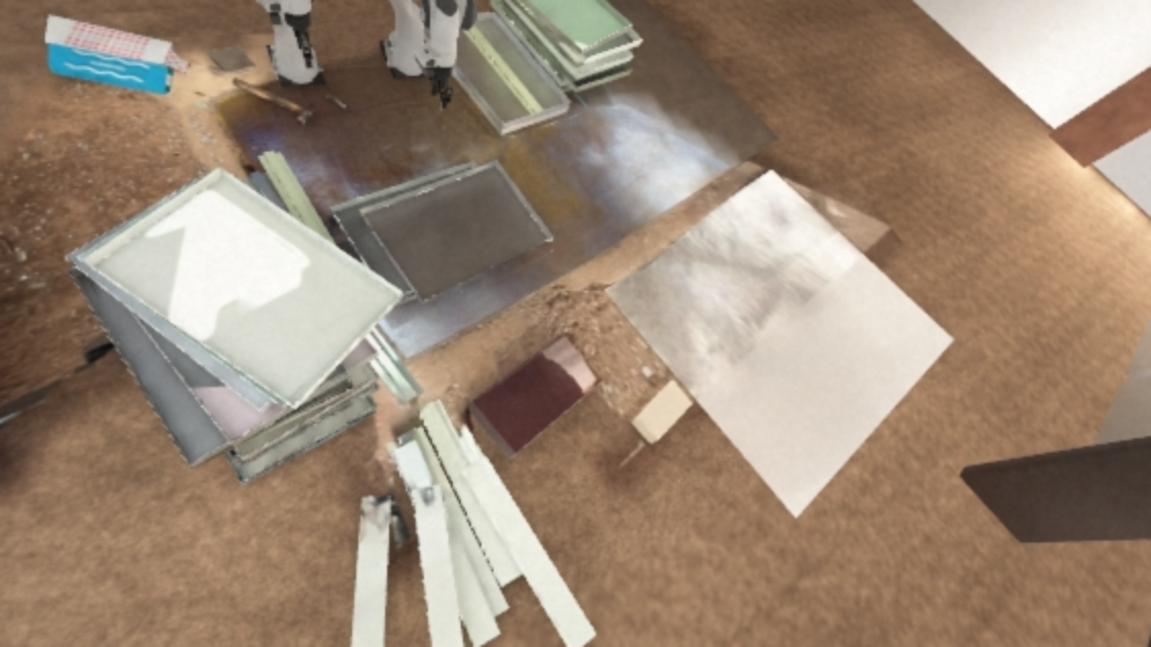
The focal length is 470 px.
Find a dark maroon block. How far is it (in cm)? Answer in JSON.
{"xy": [506, 420], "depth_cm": 149.4}
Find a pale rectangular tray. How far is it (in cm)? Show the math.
Position in the image: (306, 299)
Endpoints: (150, 212), (351, 351)
Span in pixels = √((351 - 150)² + (351 - 212)²) = 244 px
Actual span ≈ 62.9 cm
Depth = focal length × actual span / span in pixels = 470 × 62.9 / 244 = 121.2 cm
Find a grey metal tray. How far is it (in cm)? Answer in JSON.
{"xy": [457, 230], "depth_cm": 178.4}
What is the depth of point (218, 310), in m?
1.167
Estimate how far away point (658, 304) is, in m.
1.958
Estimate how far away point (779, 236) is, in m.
2.312
